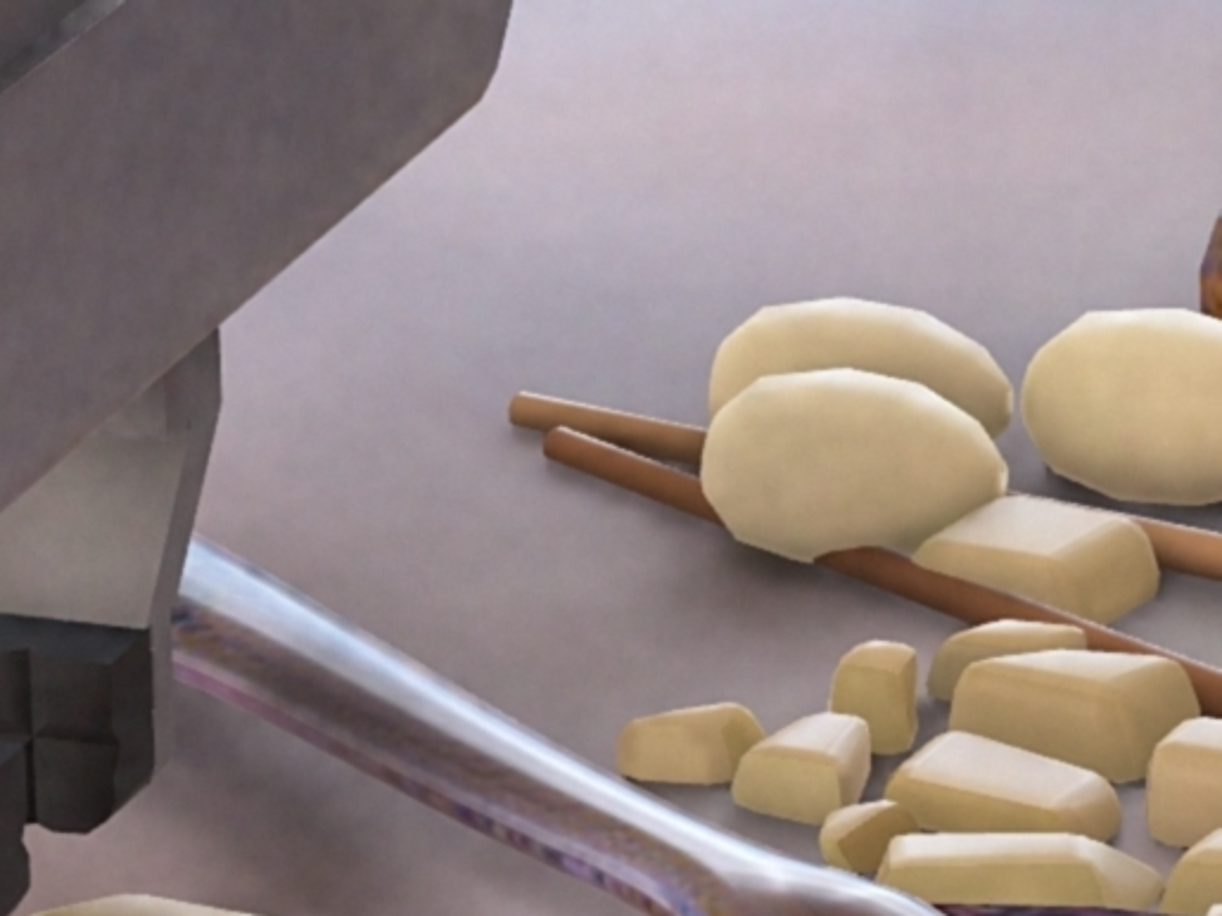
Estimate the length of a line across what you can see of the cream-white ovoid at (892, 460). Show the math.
Physical size ≈ 3.1 cm
Opposite edges: (700, 474), (998, 453)
Size in pixels = √((998 - 700)² + (474 - 453)²) = 299 px
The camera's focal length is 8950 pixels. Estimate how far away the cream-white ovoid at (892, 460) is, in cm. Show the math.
Distance = focal length × physical size / size in pixels = 8950 × 3.1 / 299 = 92.8 cm
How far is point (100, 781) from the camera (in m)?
0.830
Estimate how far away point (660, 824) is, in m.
0.816
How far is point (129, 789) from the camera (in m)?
0.832
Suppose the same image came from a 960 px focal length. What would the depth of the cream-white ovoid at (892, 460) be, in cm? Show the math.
Distance = focal length × physical size / size in pixels = 960 × 3.1 / 299 = 10.0 cm
